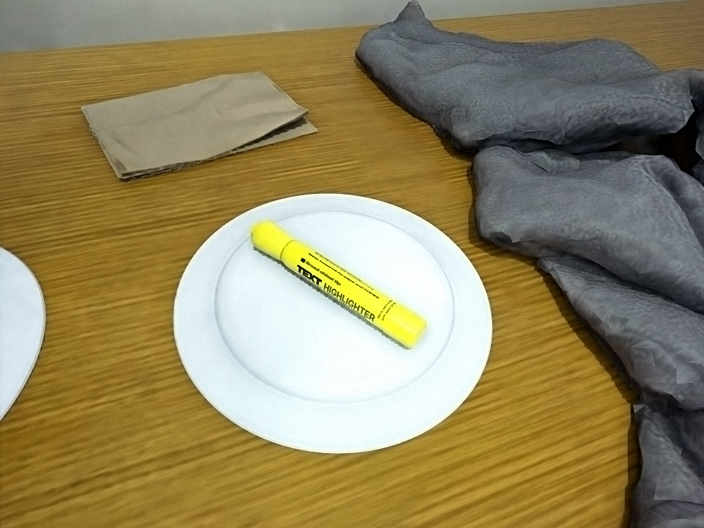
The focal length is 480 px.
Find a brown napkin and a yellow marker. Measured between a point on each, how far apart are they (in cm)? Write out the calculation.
Brown napkin: pixel (135, 140), depth ≈ 37.0 cm
Yellow marker: pixel (383, 313), depth ≈ 25.3 cm
Offset across the image ≈ 22.2 cm
Depth offset = 37.0 - 25.3 = 11.7 cm
Straight-line distance = √(offset across the image² + depth offset²) = √(22.2² + 11.7²) = 25.1 cm
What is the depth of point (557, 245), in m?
0.292
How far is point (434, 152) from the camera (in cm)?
39.9
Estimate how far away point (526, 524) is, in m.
0.214
